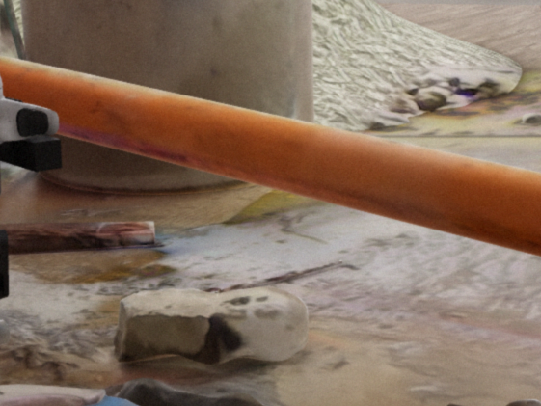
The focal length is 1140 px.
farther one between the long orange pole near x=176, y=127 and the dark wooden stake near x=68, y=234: dark wooden stake
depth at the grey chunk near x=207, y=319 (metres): 1.31
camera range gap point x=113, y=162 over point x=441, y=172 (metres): 0.93
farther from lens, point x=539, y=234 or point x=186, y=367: point x=186, y=367
